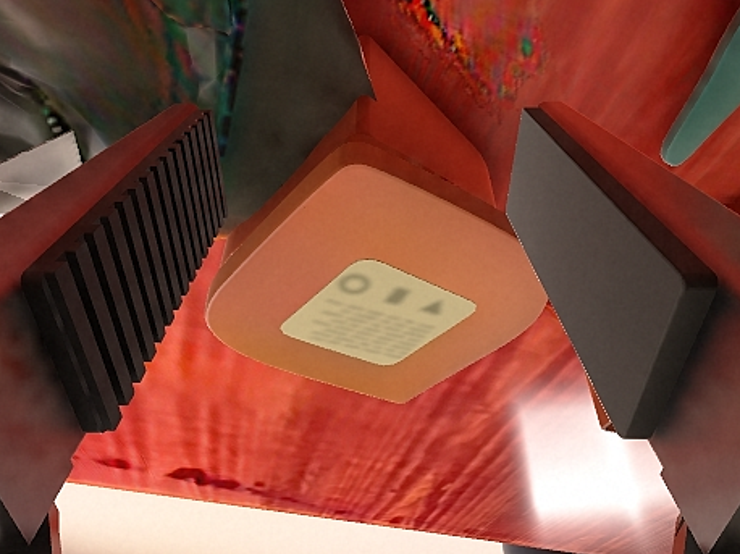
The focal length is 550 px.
Q1. Which way should the end effector shift to line up with the point at <441, 13>, left or right? Tell me briefly.
A1. From what I can see, right.

Q2. How far do I shift left or right to line up with the point at <270, 91>? No need to be exact. Tell me briefly.
A2. Probably 1 inch left.

Q3. How far to go forward till I'm level with the point at <333, 31>? No need to be exact. Tell me briefly.
A3. Roughly 2 inches.

Q4. How far off are the gripper fingertips from the labelled lid at <338, 312>? No need to be exact. Tell me briefly.
A4. 3 inches from the fingertips.

Q5. In the approach direction, what's the distance between the fingertips and the point at <270, 91>? No need to be exact. Answer in a sentence.
A5. The point at <270, 91> is 2 inches ahead.

Q6. Would the hand remain short of the point at <441, 13> following a 8 inches forward move along its axis? True or false?
A6. False

